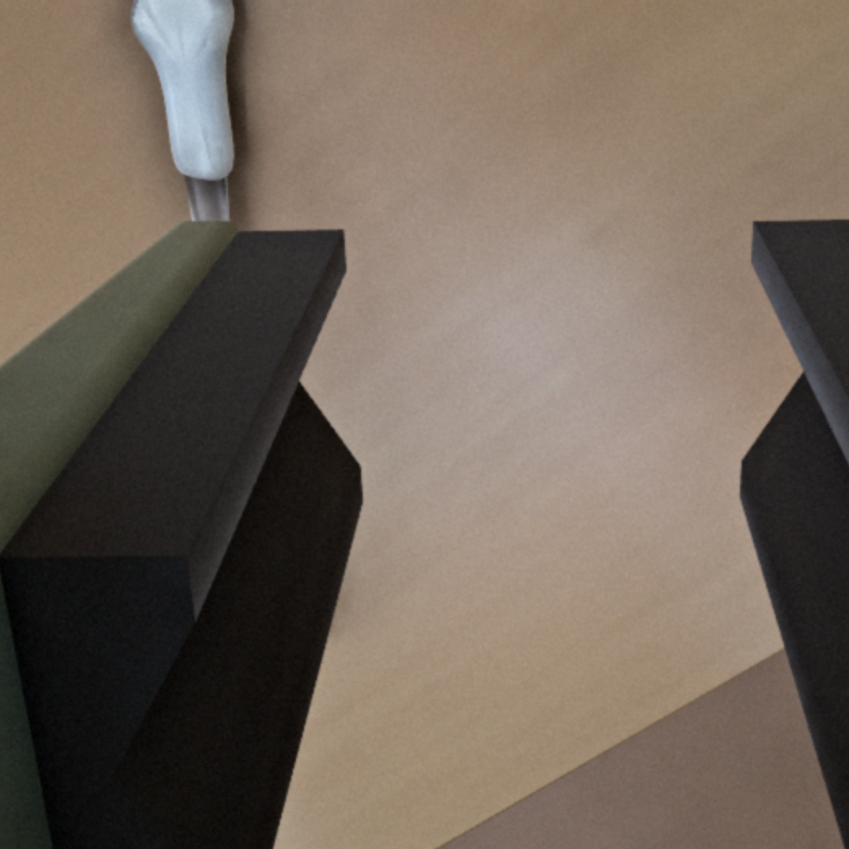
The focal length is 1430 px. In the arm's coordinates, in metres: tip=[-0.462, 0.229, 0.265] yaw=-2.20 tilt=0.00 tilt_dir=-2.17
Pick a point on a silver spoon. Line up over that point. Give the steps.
Silver spoon: at (200, 60)
Spot straight below the gripper: (539, 32)
Error right in the picture ≈ -0.063 m
Error up in the picture ≈ -0.003 m
Picture right, in the arm's axes = (cos(yaw), sin(yaw)) = (cos(-2.20), sin(-2.20)) = (-0.589, -0.808)
Picture up, in the arm's axes = (-sin(yaw), cos(yaw)) = (0.808, -0.589)
Move = error right × picture right + error up × picture up = -0.063 × (-0.589, -0.808) + (-0.003) × (0.808, -0.589) = (0.035, 0.053) m
New position = tip + move = (-0.462, 0.229) + (0.035, 0.053) = (-0.427, 0.282) m
Distance to move = √(0.035² + 0.053²) = 0.064 m
Lined up already (within 0.02 m)? 0.064 ≥ 0.02, so no
